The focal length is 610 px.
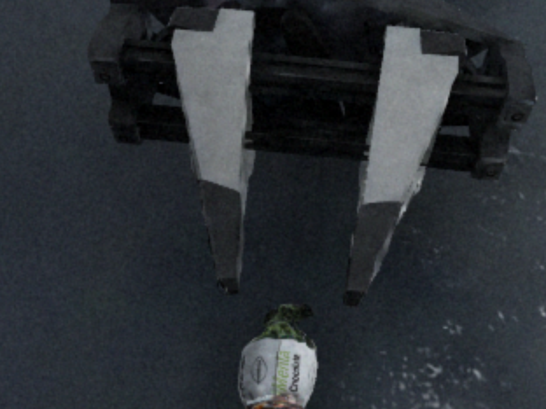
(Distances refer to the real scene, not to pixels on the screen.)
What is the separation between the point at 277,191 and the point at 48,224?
0.098 m

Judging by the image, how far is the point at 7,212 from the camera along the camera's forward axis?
0.878ft

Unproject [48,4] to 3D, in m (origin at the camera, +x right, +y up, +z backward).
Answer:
(-0.138, 0.123, -0.405)

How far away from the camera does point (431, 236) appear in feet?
0.854

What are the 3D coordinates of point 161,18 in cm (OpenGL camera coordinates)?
(-3.9, 6.7, -23.1)

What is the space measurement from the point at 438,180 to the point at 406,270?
0.202 feet

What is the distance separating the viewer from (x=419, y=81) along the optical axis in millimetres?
193

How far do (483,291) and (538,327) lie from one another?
2.5 centimetres

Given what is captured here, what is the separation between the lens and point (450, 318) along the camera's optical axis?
22.8 centimetres

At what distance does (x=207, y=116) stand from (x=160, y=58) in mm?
33

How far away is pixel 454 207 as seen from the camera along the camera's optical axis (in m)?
0.274

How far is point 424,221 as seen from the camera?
0.267 meters

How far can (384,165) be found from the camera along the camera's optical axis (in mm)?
185

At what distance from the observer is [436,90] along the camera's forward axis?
0.628 ft
